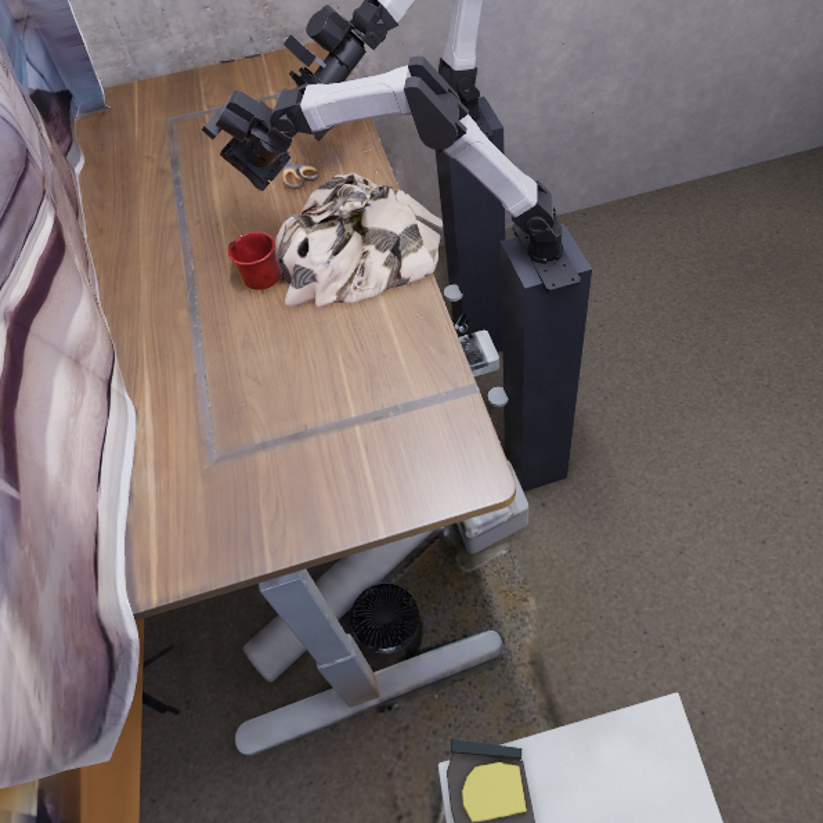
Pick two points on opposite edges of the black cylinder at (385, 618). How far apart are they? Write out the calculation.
Actual size ≈ 17.3 cm
Edge pixels: (385, 582), (385, 653)
Size in the image = 653 - 582 = 71 px
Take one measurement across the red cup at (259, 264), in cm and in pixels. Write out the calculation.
Actual size ≈ 11.5 cm
Edge pixels: (244, 233), (270, 286)
Size in the image = √((270 - 244)² + (286 - 233)²) = 59 px
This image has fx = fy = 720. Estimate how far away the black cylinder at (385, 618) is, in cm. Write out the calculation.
Distance from the camera = focal length · actual size / size in the image = 720 · 17.3 / 71 = 175.4 cm
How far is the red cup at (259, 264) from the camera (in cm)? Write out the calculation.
Distance from the camera = focal length · actual size / size in the image = 720 · 11.5 / 59 = 140.3 cm
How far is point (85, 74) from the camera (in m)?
1.741
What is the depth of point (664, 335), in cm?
237.3
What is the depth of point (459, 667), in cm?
174.8
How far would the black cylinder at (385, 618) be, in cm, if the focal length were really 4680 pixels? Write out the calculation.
Distance from the camera = focal length · actual size / size in the image = 4680 · 17.3 / 71 = 1140.3 cm
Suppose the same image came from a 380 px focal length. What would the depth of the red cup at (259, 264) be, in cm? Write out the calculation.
Distance from the camera = focal length · actual size / size in the image = 380 · 11.5 / 59 = 74.1 cm
